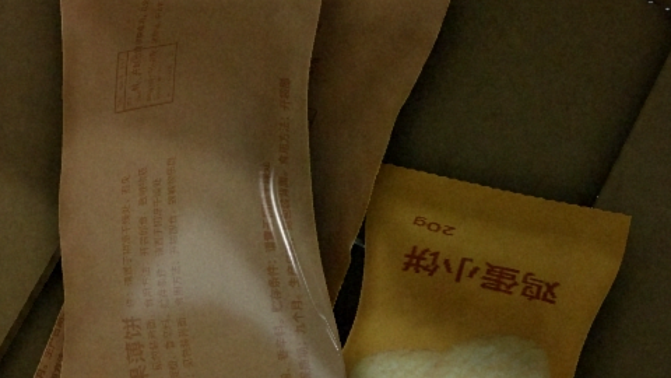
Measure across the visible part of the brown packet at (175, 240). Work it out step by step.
Actual size ≈ 5.2 cm
Endpoints: (61, 249), (315, 230)
Apparent size = √((315 − 61)² + (249 − 230)²) = 255 px
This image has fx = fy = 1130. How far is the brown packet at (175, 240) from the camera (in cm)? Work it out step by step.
Depth = focal length × actual size ÷ apparent size = 1130 × 5.2 ÷ 255 = 23.0 cm
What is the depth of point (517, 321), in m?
0.22
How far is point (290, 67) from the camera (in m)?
0.22
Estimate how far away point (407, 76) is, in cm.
24.3
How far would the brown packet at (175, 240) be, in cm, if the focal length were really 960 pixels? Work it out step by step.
Depth = focal length × actual size ÷ apparent size = 960 × 5.2 ÷ 255 = 19.6 cm
